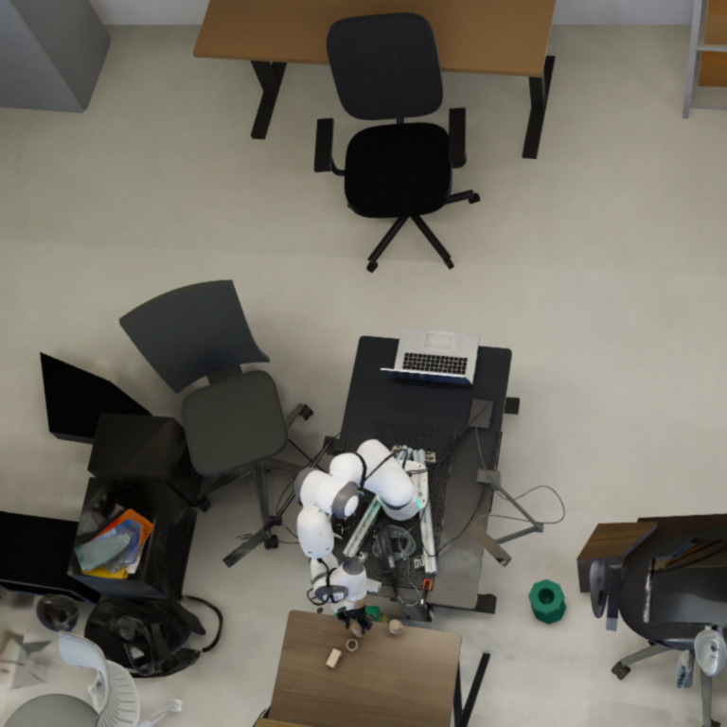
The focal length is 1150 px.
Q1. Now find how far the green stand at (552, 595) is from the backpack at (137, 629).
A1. Estimated: 1.67m.

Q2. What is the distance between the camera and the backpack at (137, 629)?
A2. I'd say 4.66m.

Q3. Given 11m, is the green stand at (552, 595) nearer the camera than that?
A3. yes

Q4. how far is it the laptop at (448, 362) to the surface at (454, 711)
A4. ~1.29m

